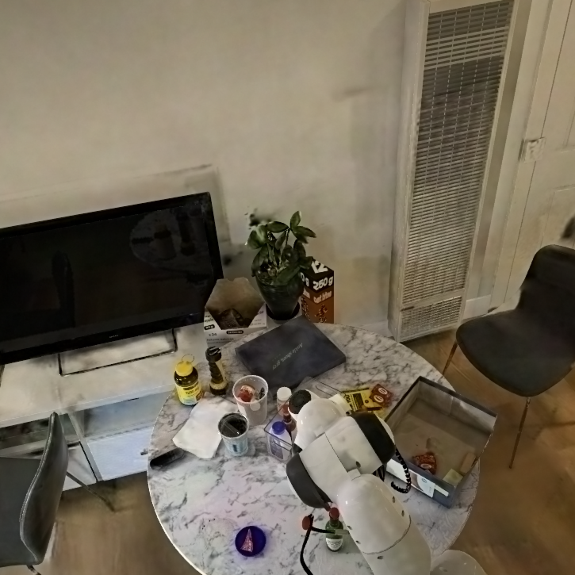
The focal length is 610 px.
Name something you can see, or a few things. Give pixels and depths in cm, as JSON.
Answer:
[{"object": "supplement jar", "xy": [189, 391], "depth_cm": 204.4}, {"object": "chair", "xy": [5, 534], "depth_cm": 208.5}, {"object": "potted plant", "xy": [283, 275], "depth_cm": 233.2}, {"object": "box", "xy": [431, 423], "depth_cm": 198.8}]

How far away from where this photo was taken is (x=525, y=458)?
2.689 m

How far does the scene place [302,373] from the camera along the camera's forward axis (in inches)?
84.42

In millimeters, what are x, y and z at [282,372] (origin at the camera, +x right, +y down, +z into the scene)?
(-17, 299, 2154)

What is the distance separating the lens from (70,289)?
7.607ft

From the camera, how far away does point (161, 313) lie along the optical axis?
248.1 cm

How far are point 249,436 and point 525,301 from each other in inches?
57.55

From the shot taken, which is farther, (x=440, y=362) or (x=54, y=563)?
(x=440, y=362)

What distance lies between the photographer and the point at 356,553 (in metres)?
1.684

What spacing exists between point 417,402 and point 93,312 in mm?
1279

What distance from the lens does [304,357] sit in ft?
7.220

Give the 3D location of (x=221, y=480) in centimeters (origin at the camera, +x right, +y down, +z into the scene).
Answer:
(-20.2, 59.2, 187.7)

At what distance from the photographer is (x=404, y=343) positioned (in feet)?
10.671

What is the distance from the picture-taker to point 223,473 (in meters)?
1.893

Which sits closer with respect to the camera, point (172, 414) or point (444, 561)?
point (444, 561)

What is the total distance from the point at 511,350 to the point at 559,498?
0.638 m

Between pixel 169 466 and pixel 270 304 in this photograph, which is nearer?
pixel 169 466

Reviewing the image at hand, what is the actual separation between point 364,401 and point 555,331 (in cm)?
107.0
